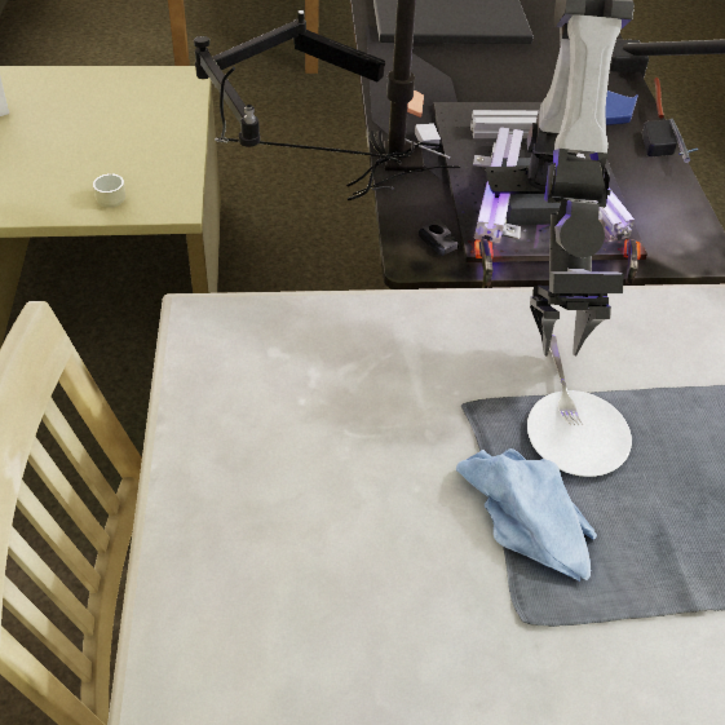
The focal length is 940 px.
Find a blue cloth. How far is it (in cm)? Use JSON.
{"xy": [525, 516], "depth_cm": 112.6}
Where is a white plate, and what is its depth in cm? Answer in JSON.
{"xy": [569, 450], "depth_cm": 124.3}
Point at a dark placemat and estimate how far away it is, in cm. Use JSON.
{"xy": [708, 474], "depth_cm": 123.7}
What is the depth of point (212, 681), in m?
1.003
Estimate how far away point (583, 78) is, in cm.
125.2
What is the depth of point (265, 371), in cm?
132.1
